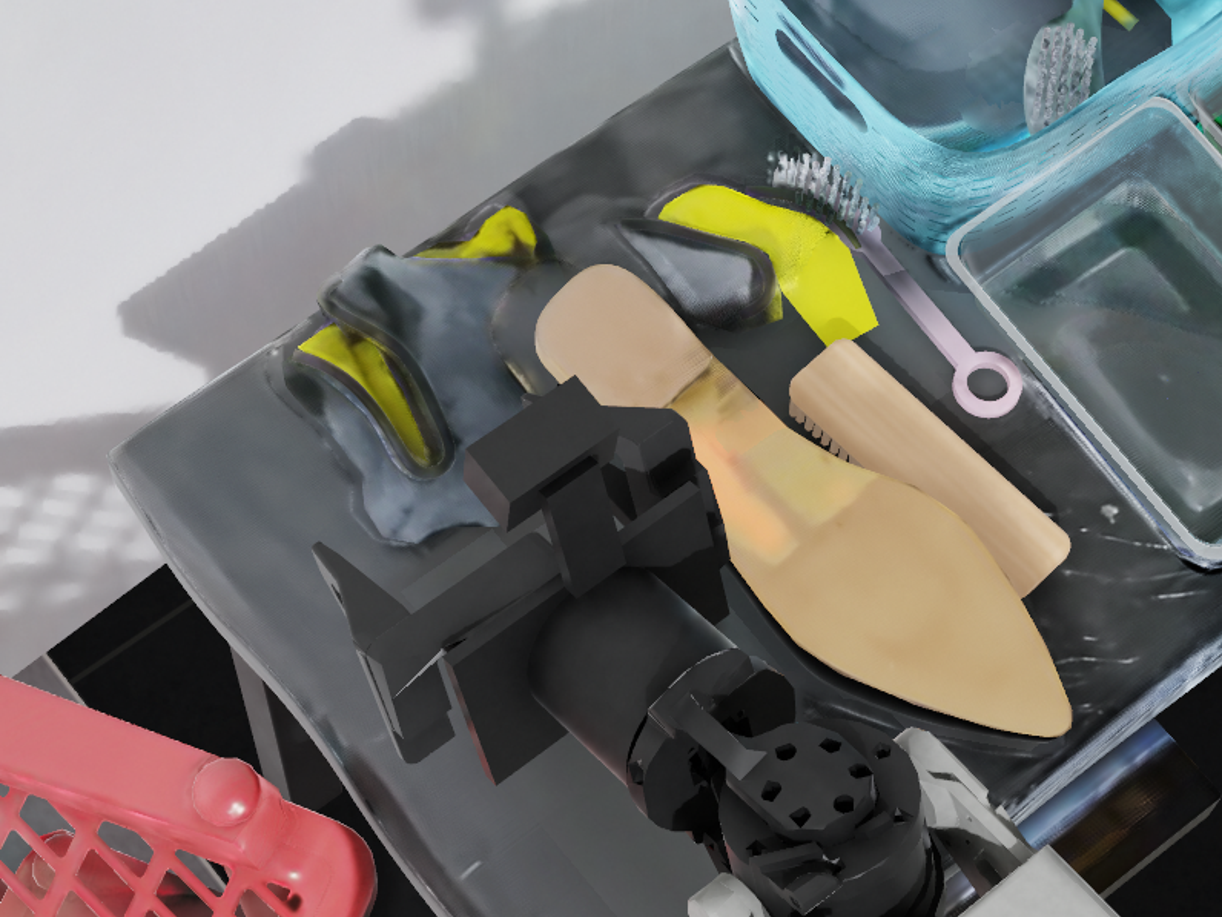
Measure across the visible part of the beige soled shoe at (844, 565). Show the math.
Actual size ≈ 27.0 cm
Opposite edges: (535, 335), (1067, 731)
Size in the image = √((1067 - 535)² + (731 - 335)²) = 663 px
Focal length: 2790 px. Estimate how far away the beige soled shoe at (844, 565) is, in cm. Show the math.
Distance from the camera = focal length × actual size / size in the image = 2790 × 27.0 / 663 = 113.6 cm
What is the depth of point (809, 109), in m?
1.23
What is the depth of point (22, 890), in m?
1.09
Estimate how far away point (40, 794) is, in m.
1.10
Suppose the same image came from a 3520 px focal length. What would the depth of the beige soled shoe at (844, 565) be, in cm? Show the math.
Distance from the camera = focal length × actual size / size in the image = 3520 × 27.0 / 663 = 143.3 cm
